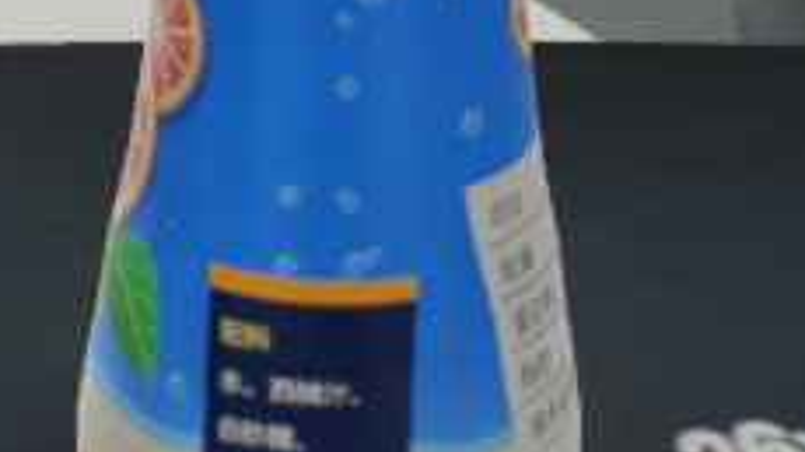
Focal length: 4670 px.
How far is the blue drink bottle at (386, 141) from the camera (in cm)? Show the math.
True size ≈ 5.4 cm
Opposite edges: (130, 141), (538, 141)
Size in pixels = 538 − 130 = 408 px
Depth = focal length × true size ÷ size in pixels = 4670 × 5.4 ÷ 408 = 61.8 cm
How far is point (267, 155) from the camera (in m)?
0.598
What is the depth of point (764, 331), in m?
0.845
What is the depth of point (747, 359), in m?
0.835
